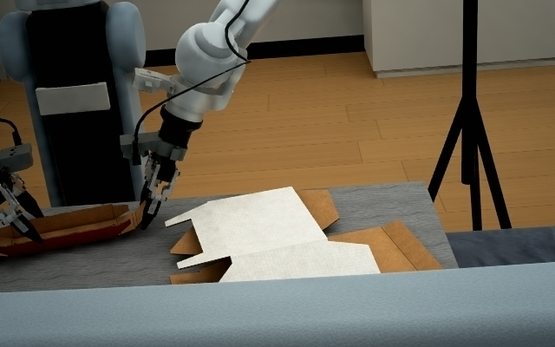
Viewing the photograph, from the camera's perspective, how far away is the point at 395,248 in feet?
4.02

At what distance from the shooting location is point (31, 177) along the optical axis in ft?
10.18

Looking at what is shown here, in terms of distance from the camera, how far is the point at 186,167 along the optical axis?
3.07 m

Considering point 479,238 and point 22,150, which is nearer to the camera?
point 22,150

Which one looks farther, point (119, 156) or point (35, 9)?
point (119, 156)

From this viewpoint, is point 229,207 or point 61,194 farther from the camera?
point 61,194

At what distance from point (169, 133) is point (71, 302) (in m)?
0.58

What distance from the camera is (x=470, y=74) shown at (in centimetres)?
165.2

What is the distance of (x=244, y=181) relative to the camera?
9.546ft

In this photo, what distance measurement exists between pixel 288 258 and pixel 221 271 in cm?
11.4

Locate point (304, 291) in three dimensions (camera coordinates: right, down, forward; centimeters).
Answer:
(2.4, 10.5, 73.2)

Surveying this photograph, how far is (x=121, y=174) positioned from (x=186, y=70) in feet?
1.76

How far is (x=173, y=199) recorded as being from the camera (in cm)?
145.2

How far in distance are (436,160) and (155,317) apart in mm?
2336

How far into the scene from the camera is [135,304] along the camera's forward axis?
73.1 centimetres

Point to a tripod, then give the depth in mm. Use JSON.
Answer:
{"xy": [473, 123], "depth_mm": 1686}

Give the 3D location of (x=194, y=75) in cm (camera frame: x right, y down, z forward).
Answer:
(-12.5, -14.8, 124.8)

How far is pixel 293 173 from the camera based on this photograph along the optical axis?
2938mm
